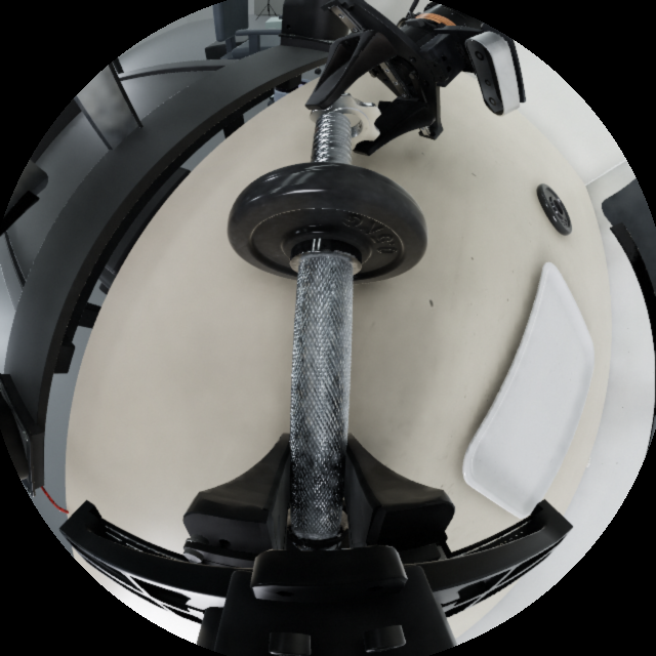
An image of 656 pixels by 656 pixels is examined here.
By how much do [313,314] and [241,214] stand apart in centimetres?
4.7

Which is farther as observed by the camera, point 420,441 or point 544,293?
point 544,293

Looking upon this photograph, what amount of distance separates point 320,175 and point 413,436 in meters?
0.164

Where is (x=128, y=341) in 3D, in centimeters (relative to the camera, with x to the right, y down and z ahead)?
(-14.5, 1.0, 12.9)

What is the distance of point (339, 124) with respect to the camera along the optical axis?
110mm

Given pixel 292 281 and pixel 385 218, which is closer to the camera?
pixel 385 218

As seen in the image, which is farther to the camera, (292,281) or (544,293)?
(544,293)

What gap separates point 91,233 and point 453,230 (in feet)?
0.966

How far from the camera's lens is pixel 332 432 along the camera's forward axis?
86 mm

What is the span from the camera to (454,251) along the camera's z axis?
173 millimetres

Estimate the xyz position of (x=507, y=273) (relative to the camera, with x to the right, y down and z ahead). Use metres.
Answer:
(0.177, -0.054, 0.182)

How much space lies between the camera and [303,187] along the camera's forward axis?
0.202 ft

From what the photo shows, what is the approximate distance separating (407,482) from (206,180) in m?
0.231

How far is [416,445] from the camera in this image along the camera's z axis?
0.148 metres

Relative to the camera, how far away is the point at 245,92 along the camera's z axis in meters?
0.133

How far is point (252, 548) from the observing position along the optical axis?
0.040m

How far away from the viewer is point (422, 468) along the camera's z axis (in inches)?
5.78
